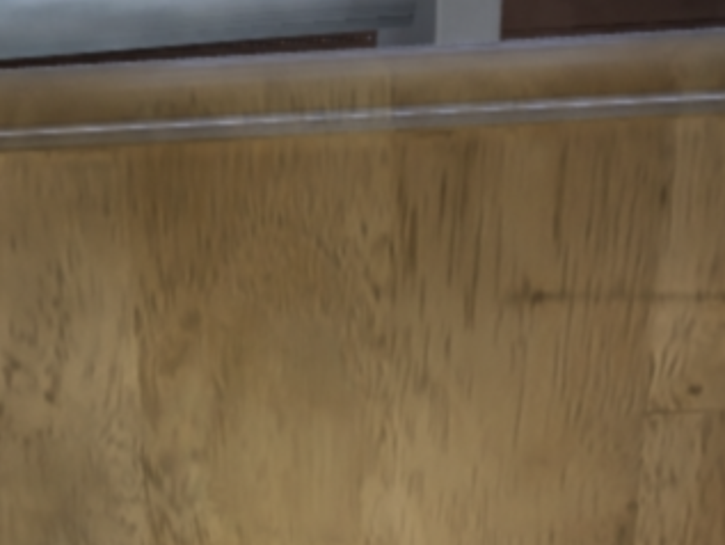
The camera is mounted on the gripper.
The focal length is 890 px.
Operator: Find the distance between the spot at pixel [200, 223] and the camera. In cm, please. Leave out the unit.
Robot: 21.6
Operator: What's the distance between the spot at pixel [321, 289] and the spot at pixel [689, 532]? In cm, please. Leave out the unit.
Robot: 11.6
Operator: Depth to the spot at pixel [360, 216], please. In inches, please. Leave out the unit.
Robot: 8.7
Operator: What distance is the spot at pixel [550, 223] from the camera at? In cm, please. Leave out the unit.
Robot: 22.9
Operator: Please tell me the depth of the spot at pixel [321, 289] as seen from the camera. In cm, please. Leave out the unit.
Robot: 22.3
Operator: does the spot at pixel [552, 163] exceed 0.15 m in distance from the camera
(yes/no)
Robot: Yes.
